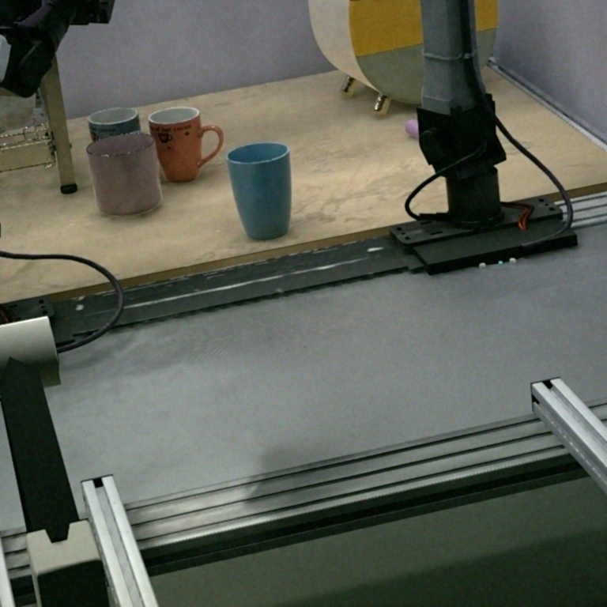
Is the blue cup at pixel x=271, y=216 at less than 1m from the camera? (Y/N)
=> N.
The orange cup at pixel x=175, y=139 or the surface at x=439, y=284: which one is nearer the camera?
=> The surface at x=439, y=284.
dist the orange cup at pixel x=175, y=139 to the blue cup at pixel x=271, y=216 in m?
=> 0.28m.
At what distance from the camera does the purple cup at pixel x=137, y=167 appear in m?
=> 2.41m.
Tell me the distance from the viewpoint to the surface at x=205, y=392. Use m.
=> 1.92m.
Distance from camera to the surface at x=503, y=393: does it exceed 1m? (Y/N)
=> Y.
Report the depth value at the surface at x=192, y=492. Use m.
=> 1.72m.
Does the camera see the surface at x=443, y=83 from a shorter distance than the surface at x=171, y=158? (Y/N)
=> Y.
